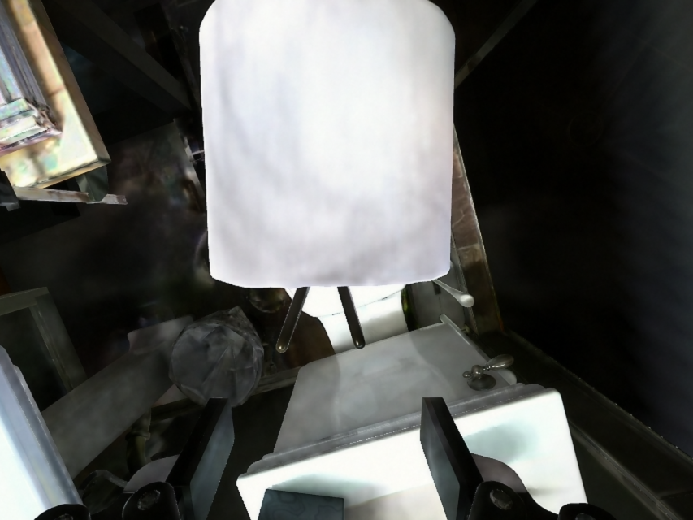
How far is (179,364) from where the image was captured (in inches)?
39.00

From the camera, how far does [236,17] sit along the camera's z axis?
0.12 meters

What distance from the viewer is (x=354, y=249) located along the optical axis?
0.12 meters

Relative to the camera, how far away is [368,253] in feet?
0.41

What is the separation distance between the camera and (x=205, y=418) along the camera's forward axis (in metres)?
0.11

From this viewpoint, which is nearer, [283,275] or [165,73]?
[283,275]

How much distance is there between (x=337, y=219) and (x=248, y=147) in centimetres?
4.3

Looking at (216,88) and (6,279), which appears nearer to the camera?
(216,88)

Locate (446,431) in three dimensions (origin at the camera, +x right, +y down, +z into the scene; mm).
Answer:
(33, 57, 111)

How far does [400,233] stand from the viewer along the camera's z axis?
0.426 feet

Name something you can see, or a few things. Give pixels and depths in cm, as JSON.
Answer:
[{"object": "bin liner", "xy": [239, 354], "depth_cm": 110.1}, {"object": "white rounded block", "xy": [377, 162], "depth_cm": 12.3}, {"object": "toilet flush lever", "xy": [499, 363], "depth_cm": 53.9}]

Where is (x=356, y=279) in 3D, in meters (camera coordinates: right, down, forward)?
(0.003, 0.007, 0.125)

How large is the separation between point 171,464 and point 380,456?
43.0cm

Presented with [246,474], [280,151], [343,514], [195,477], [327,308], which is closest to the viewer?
[195,477]

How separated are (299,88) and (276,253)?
6.0 centimetres

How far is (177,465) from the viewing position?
95 mm

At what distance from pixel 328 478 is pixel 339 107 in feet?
1.65

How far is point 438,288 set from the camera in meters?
1.09
